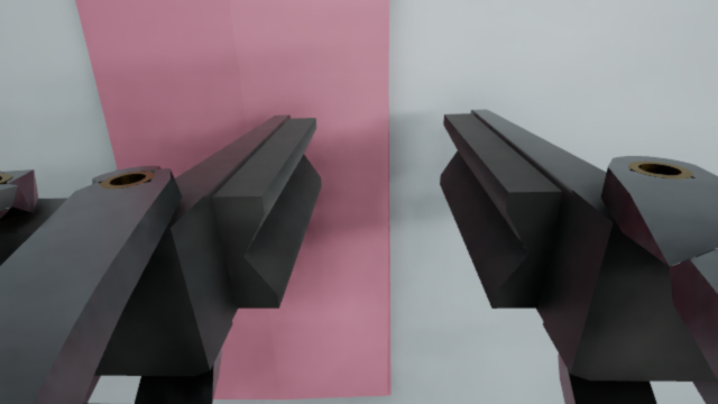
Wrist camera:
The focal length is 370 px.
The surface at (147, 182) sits 4.5 cm from the camera.
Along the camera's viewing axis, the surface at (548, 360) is 17.7 cm out.
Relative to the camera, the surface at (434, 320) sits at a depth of 16.9 cm.
